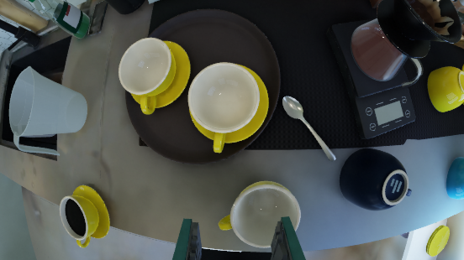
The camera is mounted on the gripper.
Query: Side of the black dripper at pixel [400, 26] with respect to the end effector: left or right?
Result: right
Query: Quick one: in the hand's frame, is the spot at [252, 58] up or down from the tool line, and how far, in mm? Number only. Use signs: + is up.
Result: +59
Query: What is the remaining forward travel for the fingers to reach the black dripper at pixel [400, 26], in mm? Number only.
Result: 129
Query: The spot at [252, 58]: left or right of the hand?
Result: right
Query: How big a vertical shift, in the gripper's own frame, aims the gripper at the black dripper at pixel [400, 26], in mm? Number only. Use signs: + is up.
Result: +130
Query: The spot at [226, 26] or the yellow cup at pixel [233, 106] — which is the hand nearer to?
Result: yellow cup at pixel [233, 106]
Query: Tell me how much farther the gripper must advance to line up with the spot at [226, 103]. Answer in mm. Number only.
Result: 239
